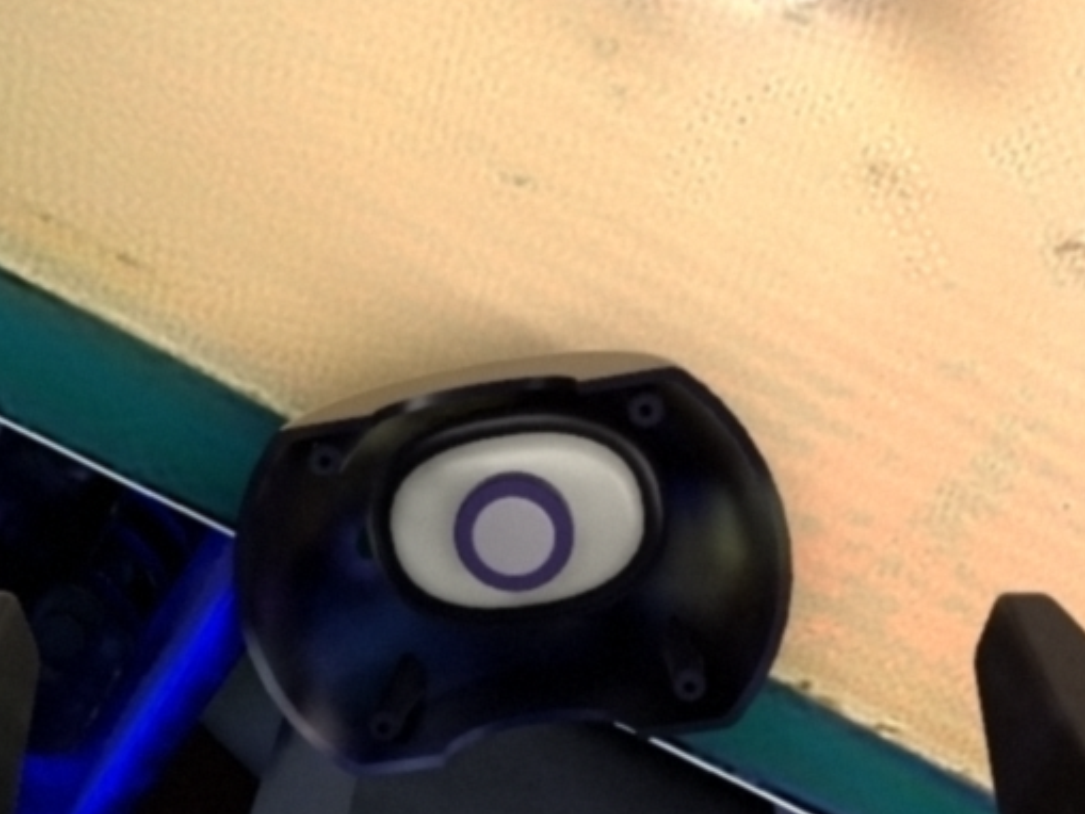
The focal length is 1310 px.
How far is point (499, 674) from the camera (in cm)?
23.2
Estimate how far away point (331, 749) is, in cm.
20.8
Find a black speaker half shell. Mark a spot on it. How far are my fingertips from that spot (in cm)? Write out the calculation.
Where the fingertips would meet: at (506, 626), depth: about 11.8 cm
Black speaker half shell: at (538, 489), depth: about 21.8 cm
Forward = object depth - fingertip depth = 21.8 - 11.8 = 10.0 cm
Right of the fingertips: about 0.5 cm
Down from the fingertips: about -0.8 cm
Straight-line distance = sqrt(forward^2 + right^2 + down^2) = sqrt(10.0^2 + 0.5^2 + (-0.8)^2) = 10.0 cm
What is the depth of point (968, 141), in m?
0.218
